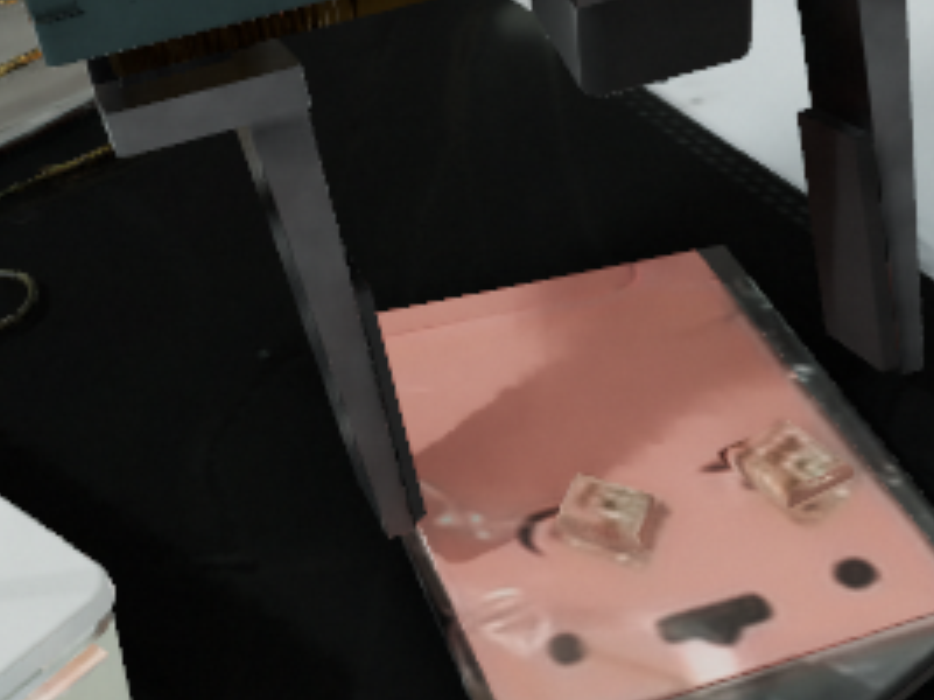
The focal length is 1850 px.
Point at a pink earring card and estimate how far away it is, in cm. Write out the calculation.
Position in the image: (715, 572)
Edges: (419, 584), (915, 486)
Size in the image = sqrt((915 - 419)^2 + (584 - 486)^2) = 506 px
True size: about 8.3 cm
Distance from the camera = focal length * true size / size in the image = 1850 * 8.3 / 506 = 30.3 cm
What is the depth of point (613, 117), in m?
0.393
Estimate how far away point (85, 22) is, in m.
0.237
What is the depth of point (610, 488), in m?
0.303
